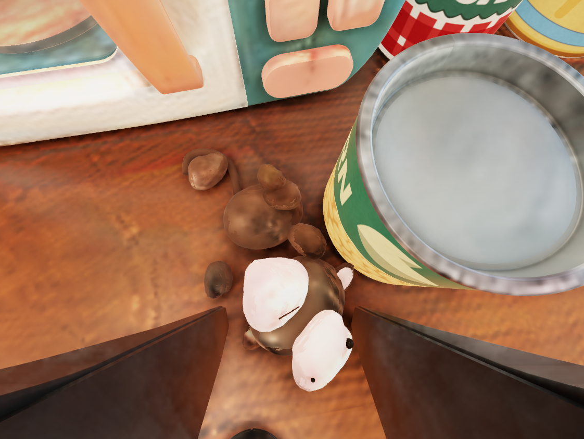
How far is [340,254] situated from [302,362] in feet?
0.16

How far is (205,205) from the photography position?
10.7cm

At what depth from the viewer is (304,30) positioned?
7.8 cm

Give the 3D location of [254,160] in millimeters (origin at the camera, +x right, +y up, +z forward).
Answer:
(-18, 28, 113)

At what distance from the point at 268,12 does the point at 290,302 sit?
87 millimetres

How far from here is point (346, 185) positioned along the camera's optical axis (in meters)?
0.07

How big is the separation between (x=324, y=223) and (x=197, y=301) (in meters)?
0.06

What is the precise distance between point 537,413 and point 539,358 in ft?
0.04

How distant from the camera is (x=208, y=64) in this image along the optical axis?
88 millimetres

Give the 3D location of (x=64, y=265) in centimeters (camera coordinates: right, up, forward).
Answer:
(-9.8, -2.0, 9.9)

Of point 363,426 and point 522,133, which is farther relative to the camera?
point 363,426

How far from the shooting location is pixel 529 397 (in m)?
0.03

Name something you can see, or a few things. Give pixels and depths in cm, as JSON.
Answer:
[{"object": "toy", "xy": [300, 315], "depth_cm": 7.2}]

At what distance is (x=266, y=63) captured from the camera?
0.09 metres

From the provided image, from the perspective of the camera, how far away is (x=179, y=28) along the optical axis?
8.0 centimetres

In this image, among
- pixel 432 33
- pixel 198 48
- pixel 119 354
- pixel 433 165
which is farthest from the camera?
pixel 432 33

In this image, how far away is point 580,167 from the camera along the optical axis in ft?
0.21

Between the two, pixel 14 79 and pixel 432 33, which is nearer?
pixel 14 79
